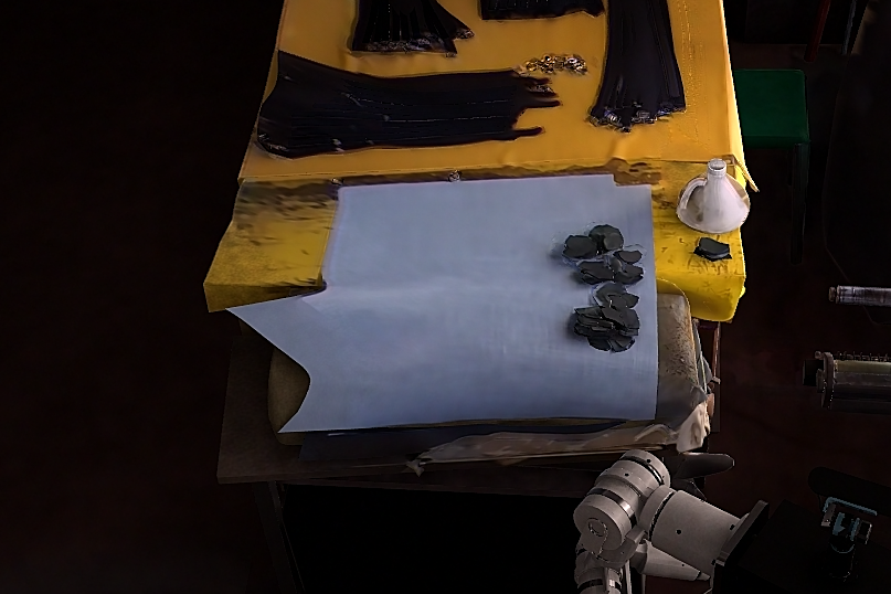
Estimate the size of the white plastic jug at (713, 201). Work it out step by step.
Actual size ≈ 15.4 cm
Edge pixels: (691, 179), (739, 227)
Size in the image = √((739 - 691)² + (227 - 179)²) = 68 px
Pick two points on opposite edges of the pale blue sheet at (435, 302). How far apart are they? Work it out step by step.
Actual size ≈ 95.2 cm
Edge pixels: (226, 310), (656, 295)
Size in the image = √((656 - 226)² + (310 - 295)²) = 430 px
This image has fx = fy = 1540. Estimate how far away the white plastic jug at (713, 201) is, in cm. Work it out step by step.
Distance = focal length × actual size / size in the image = 1540 × 15.4 / 68 = 348.8 cm
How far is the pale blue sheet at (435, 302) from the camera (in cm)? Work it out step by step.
Distance = focal length × actual size / size in the image = 1540 × 95.2 / 430 = 340.9 cm
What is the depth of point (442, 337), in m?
3.324
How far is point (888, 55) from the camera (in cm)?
413.3
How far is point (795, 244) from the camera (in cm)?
449.5
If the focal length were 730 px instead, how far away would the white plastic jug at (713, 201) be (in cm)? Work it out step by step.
Distance = focal length × actual size / size in the image = 730 × 15.4 / 68 = 165.3 cm
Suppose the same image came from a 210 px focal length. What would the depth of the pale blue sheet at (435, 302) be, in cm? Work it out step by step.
Distance = focal length × actual size / size in the image = 210 × 95.2 / 430 = 46.5 cm
